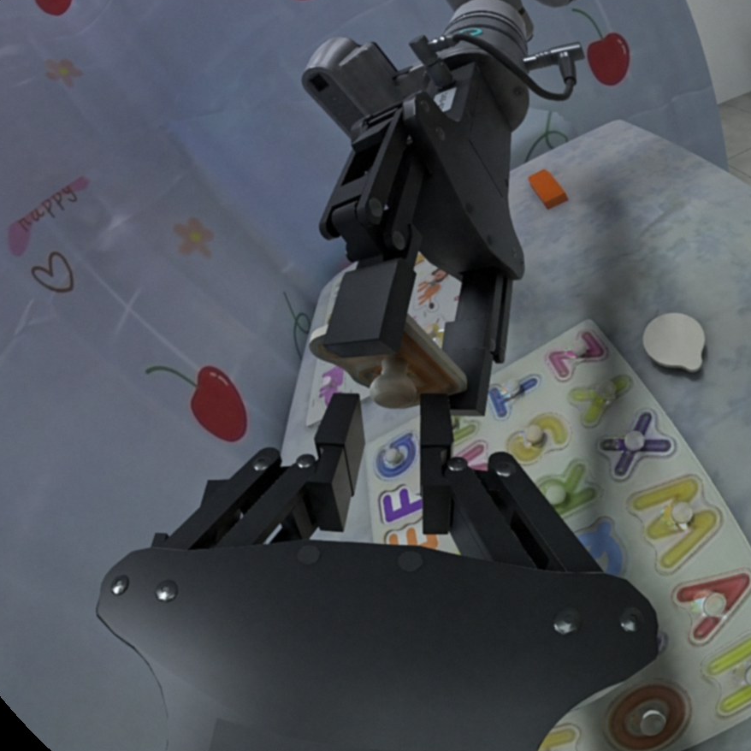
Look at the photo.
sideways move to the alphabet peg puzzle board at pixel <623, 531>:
Right by 12 centimeters
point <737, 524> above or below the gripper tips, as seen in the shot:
Below
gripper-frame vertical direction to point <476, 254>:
Up
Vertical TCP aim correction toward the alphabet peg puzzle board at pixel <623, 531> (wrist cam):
Down
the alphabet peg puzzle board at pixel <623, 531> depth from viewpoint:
18 centimeters
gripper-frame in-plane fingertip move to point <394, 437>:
Left by 2 centimeters; down by 15 centimeters
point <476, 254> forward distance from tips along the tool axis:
5 centimeters
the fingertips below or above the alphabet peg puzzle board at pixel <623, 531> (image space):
Above
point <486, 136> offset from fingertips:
Right by 3 centimeters; up by 8 centimeters; forward by 7 centimeters
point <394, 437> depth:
33 centimeters
